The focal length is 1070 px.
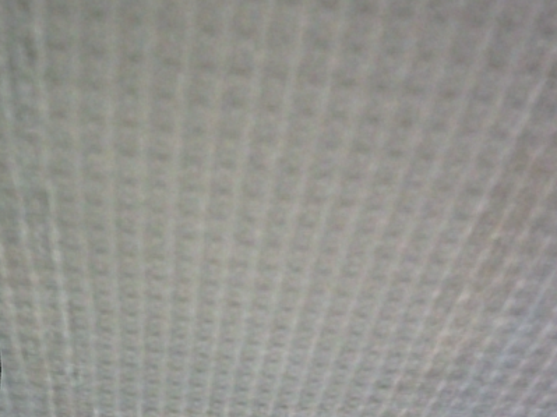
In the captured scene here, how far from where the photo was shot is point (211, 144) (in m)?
0.265

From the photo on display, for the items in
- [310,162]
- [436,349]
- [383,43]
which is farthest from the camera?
[436,349]

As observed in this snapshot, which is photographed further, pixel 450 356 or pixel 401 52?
pixel 450 356

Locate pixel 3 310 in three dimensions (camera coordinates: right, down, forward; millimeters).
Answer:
(-85, 32, 335)

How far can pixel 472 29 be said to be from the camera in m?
0.229

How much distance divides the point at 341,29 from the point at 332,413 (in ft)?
0.630

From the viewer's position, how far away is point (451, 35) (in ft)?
0.757

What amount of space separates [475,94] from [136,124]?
3.20 inches

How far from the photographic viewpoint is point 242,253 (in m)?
0.303

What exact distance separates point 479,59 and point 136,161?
0.296 feet

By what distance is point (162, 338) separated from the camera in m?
0.345

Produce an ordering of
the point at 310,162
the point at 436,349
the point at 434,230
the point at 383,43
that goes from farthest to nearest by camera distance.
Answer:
the point at 436,349, the point at 434,230, the point at 310,162, the point at 383,43

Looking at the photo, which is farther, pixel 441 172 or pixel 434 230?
pixel 434 230

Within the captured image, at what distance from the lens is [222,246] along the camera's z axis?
301 millimetres

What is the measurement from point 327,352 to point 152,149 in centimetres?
11.2

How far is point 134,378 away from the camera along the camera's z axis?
0.369m

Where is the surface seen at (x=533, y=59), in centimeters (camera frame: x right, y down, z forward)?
(5.7, -3.3, 23.5)

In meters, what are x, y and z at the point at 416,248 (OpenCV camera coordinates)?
(0.039, 0.011, 0.298)

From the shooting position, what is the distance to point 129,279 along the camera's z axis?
31.7cm

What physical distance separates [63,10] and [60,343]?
0.493 ft

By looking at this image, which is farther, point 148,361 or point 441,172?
point 148,361

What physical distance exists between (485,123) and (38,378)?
0.637ft

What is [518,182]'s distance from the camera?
0.890 ft
